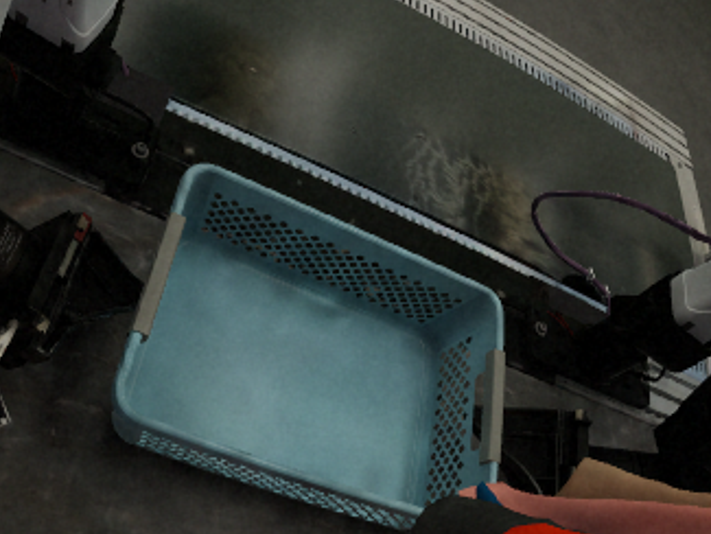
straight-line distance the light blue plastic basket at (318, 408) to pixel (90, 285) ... 22.1 centimeters.
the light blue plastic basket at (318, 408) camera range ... 60.7 centimeters.
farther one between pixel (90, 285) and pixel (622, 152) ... Pixel (622, 152).
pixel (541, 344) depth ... 76.2 centimeters.
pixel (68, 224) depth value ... 44.2 centimeters.
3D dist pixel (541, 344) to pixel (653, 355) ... 12.1 centimeters.
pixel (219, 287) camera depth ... 60.9 centimeters.
